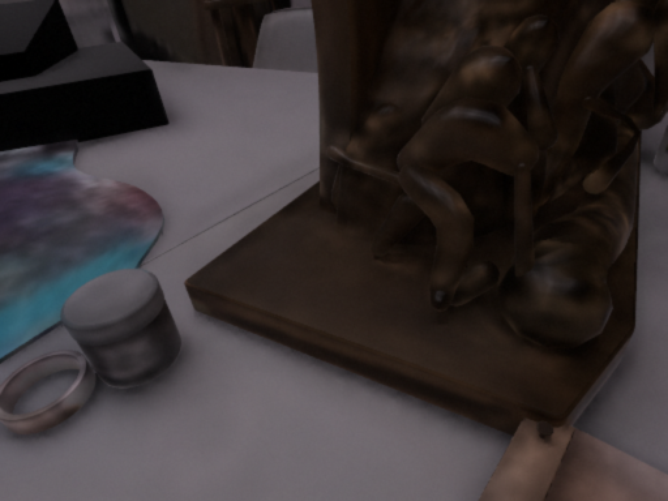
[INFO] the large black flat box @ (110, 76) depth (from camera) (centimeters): 69
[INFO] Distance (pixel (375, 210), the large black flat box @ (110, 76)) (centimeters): 60
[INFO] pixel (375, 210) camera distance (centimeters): 33
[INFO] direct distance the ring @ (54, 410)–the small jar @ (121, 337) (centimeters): 6
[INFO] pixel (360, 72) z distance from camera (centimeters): 31
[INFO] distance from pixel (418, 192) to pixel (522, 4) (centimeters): 17
